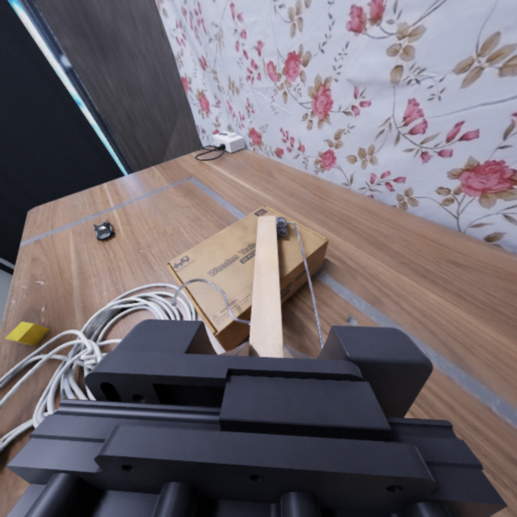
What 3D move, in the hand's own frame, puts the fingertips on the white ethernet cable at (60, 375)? Left 24.7 cm, down 8.7 cm, forward 1.8 cm.
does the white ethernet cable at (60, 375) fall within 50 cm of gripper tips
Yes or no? Yes.
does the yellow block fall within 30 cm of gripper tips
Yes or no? No.
